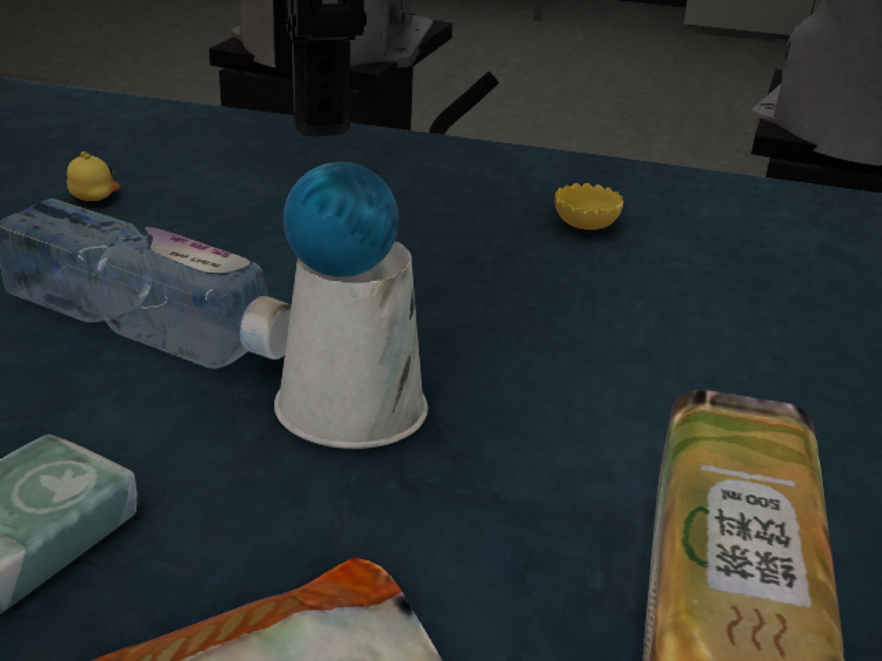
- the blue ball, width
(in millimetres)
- The breadth of the blue ball is about 50mm.
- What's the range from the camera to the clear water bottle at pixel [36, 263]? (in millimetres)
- The clear water bottle at pixel [36, 263] has a depth from the camera of 576mm.
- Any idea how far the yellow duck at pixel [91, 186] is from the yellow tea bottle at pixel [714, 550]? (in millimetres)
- The straight-line distance between the yellow duck at pixel [91, 186] and the yellow tea bottle at pixel [714, 550] is 505mm.
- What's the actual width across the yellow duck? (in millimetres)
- Measured across, the yellow duck comes to 33mm.
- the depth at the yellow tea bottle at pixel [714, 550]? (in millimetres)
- The depth of the yellow tea bottle at pixel [714, 550] is 361mm.
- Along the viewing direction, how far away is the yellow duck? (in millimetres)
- Seen from the camera, the yellow duck lies at a depth of 707mm.
